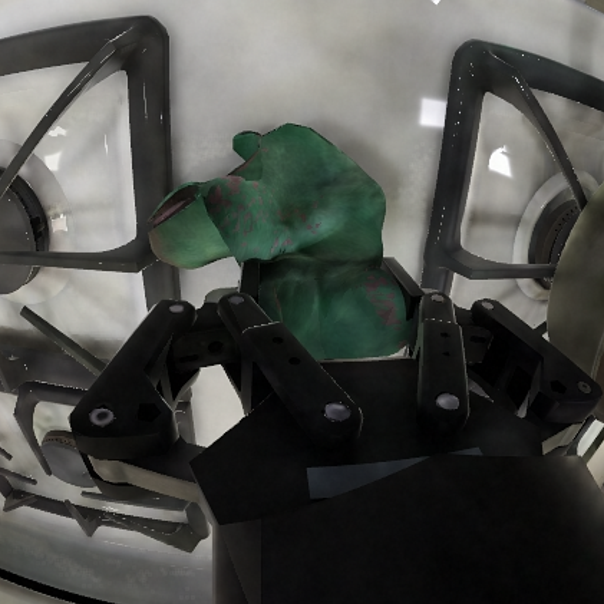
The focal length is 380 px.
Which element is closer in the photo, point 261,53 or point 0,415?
point 261,53

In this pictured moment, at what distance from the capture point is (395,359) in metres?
0.105

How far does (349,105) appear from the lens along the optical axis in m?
0.165

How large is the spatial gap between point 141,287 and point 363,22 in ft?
0.636

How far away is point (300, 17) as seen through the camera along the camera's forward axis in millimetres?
140

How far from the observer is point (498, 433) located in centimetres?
7.9

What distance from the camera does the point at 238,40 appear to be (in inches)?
5.65

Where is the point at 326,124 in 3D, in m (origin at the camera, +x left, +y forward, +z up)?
(-0.013, 0.169, 0.084)

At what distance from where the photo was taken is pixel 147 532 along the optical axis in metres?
0.309

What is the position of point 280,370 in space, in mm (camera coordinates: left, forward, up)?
(5, 85, -16)

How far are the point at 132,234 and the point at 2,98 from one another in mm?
117

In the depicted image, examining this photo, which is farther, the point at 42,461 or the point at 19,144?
the point at 42,461

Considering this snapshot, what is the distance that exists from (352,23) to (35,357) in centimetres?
28.5

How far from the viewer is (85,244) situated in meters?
0.210

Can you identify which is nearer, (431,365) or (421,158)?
(431,365)

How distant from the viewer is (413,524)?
3.8 centimetres

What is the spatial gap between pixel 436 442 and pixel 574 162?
9.63 inches
